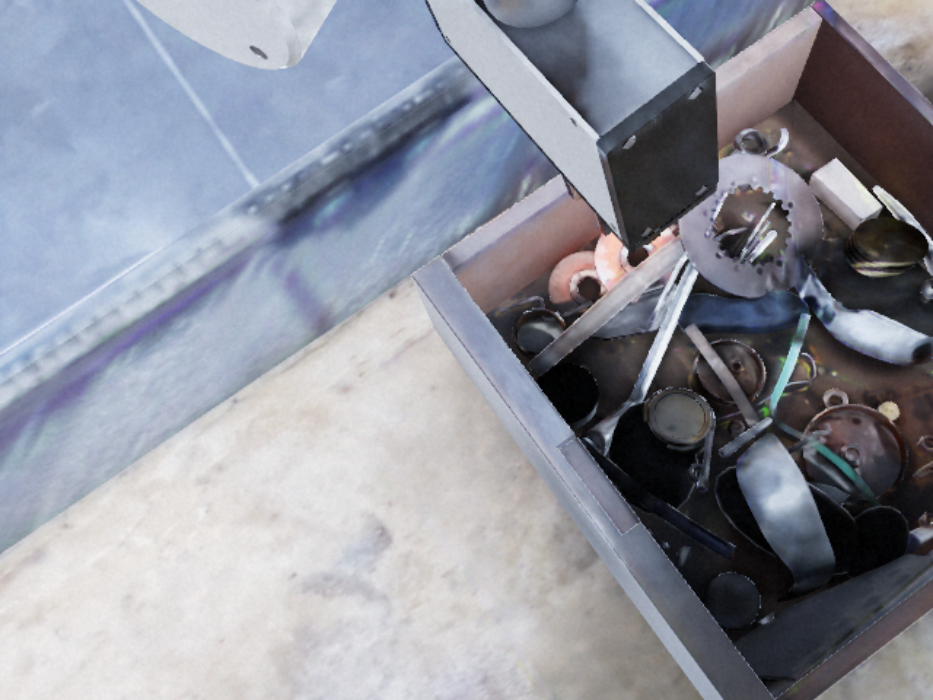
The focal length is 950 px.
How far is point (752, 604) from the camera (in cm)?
53.9
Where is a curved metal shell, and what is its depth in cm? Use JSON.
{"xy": [895, 312], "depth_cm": 57.5}
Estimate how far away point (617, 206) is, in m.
0.342
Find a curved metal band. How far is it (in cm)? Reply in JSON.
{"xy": [779, 481], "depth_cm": 53.2}
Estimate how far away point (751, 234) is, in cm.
62.9
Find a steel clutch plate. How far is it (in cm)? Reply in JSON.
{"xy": [734, 271], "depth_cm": 60.4}
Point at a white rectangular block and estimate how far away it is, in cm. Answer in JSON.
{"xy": [844, 197], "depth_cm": 60.6}
